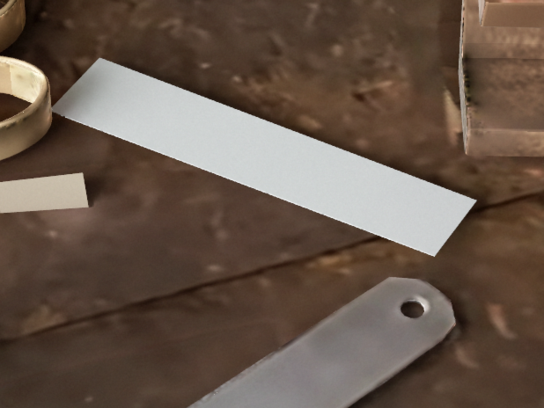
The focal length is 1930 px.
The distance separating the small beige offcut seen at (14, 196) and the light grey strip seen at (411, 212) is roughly 4 inches.
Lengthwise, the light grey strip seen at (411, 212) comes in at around 5 inches.
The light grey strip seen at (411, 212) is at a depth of 20 inches.
